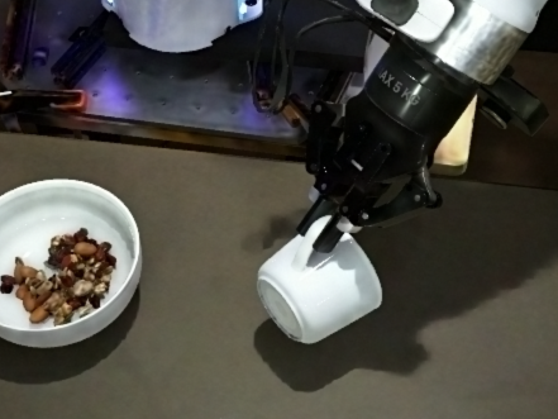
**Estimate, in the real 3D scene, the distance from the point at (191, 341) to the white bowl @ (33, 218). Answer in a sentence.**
A string stretched from the point at (191, 341) to the white bowl @ (33, 218) would measure 0.193 m.

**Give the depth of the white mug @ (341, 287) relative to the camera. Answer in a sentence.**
The distance from the camera to the white mug @ (341, 287) is 0.922 m.

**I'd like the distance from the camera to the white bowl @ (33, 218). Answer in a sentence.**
From the viewpoint of this photo, the white bowl @ (33, 218) is 1.063 m away.

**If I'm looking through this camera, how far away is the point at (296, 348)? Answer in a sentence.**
The photo places the point at (296, 348) at a depth of 1.007 m.

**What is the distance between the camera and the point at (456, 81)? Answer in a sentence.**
The distance from the camera to the point at (456, 81) is 0.829 m.

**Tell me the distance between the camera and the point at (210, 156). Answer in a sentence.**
Looking through the camera, the point at (210, 156) is about 1.144 m away.

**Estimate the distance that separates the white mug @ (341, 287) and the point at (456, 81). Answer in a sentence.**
The vector from the white mug @ (341, 287) to the point at (456, 81) has a length of 0.197 m.

